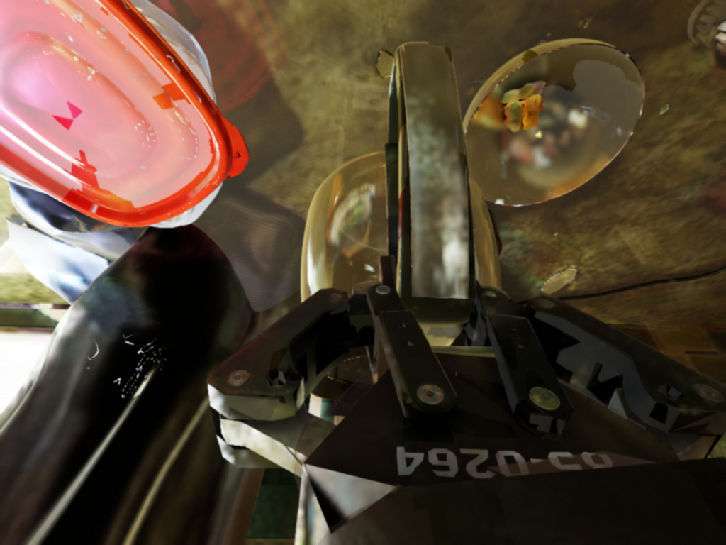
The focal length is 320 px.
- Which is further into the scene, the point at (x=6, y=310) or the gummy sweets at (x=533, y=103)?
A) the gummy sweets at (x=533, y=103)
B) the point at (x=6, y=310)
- B) the point at (x=6, y=310)
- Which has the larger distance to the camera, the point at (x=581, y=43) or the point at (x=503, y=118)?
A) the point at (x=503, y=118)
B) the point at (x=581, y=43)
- A) the point at (x=503, y=118)
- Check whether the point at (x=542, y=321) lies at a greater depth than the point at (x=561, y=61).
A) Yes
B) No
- B) No
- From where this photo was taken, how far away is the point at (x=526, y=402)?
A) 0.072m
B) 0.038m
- A) 0.072m
